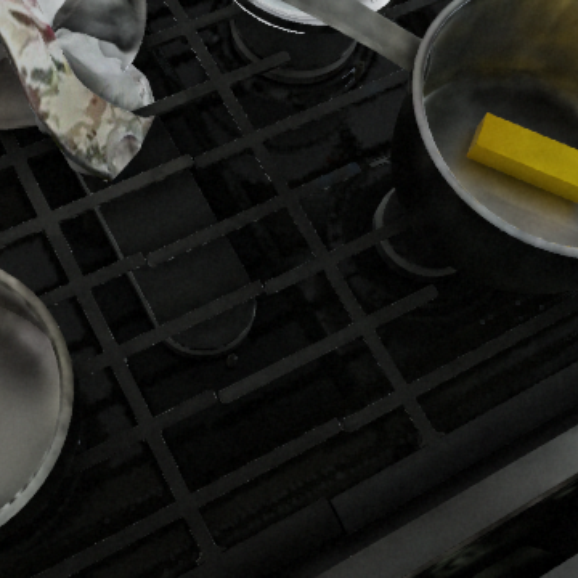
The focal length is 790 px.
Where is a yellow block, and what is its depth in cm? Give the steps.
Location: (573, 182)
Edge pixels: (524, 181), (543, 136)
Apparent size = √((543 − 524)² + (181 − 136)²) = 49 px
Actual size ≈ 3.2 cm
Distance from the camera = focal length × actual size / apparent size = 790 × 3.2 / 49 = 51.6 cm
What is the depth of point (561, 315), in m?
0.524
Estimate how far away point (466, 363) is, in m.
0.507
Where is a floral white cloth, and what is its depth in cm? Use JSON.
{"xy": [95, 87], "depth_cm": 53.2}
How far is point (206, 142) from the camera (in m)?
0.610
